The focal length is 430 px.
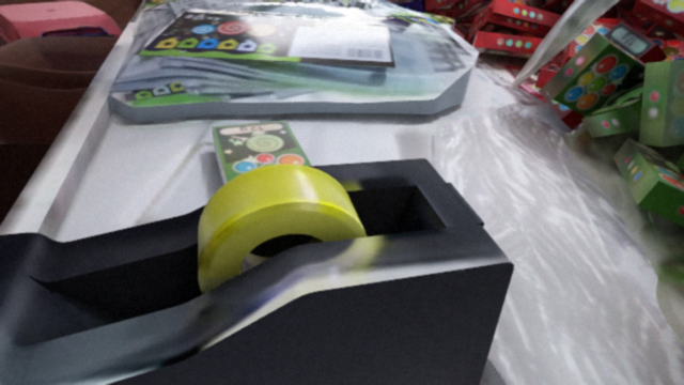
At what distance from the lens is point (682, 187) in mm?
219

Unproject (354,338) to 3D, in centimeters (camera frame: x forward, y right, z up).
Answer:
(11.2, 0.3, -3.8)

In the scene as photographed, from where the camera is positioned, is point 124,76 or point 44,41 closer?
point 124,76

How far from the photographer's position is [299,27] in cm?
37.6

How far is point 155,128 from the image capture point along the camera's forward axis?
29.2cm

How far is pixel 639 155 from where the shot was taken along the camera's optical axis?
0.250 m

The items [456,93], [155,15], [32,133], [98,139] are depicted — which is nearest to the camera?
[98,139]

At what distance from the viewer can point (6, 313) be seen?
0.108 metres

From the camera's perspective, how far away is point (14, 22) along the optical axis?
119.5cm

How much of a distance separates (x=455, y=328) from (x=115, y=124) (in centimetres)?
26.5

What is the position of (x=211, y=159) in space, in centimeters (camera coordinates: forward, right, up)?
(26.6, -8.0, 2.0)

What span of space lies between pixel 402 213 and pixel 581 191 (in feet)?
0.549

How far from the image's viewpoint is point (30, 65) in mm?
953

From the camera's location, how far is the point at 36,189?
0.207 m

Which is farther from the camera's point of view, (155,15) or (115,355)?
(155,15)

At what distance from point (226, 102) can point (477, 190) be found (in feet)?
0.592

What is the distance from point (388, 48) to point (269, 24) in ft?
0.358
